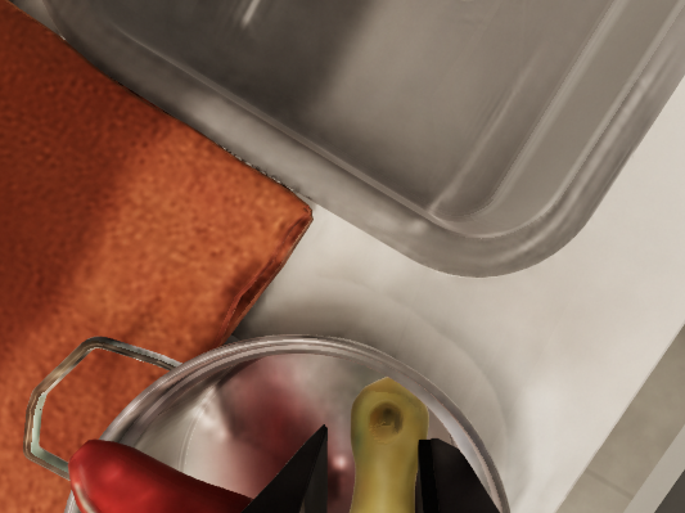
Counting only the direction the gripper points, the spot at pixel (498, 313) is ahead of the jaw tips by 0.025 m.
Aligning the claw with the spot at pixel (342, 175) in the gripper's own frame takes 0.011 m to the left and 0.081 m up.
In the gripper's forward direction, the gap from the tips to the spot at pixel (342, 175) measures 0.023 m.
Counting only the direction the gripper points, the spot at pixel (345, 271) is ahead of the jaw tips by 0.025 m.
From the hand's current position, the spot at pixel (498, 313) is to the right.
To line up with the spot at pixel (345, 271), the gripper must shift left.
